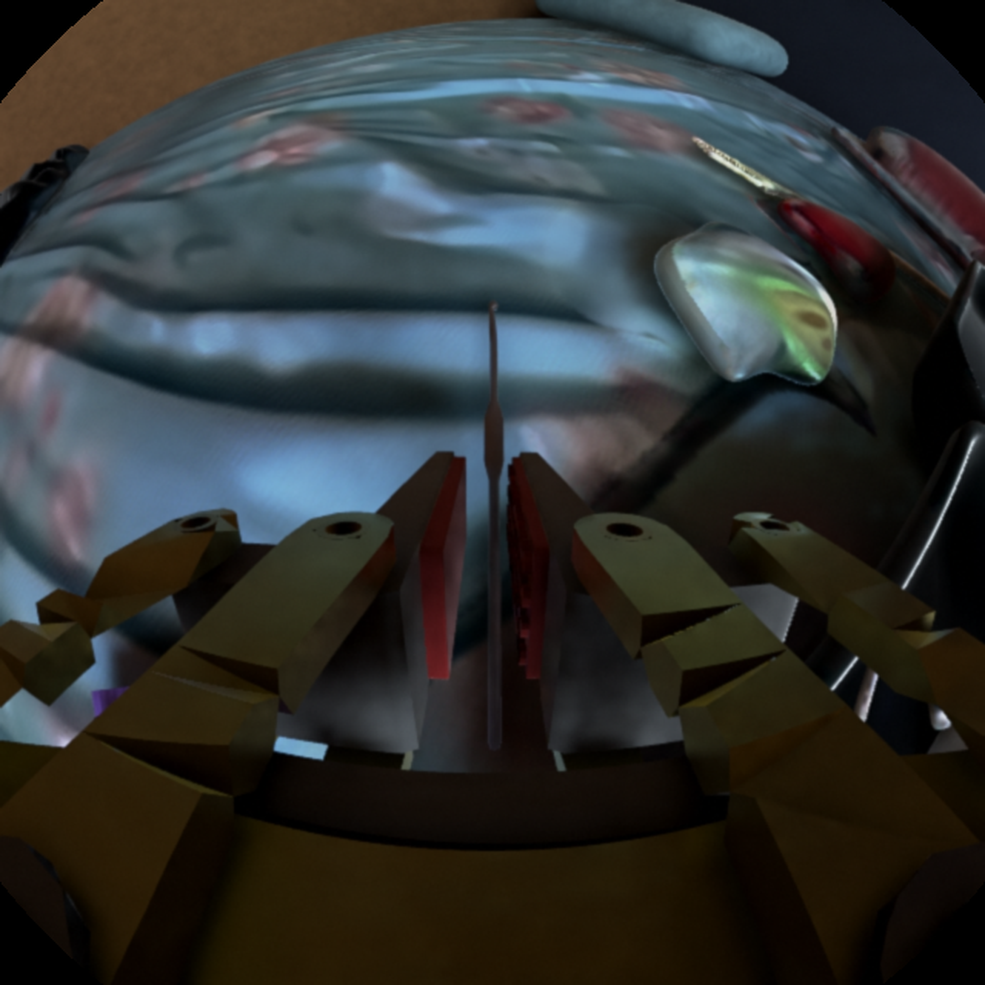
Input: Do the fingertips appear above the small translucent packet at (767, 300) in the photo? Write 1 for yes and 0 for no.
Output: 0.
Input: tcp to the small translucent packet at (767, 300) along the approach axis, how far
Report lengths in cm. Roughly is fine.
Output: 3 cm.
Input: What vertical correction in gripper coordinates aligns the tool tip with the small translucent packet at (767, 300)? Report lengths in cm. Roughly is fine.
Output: Up: 6 cm.
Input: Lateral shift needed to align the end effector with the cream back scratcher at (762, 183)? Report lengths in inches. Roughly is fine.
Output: Right: 7 in.
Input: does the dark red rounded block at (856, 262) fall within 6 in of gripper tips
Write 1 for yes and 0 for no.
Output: 0
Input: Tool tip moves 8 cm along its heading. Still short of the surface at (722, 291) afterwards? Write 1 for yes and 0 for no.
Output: 0
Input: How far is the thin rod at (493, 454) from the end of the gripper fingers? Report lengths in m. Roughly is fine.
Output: 0.02 m.
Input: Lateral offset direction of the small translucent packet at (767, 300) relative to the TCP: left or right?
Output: Right.
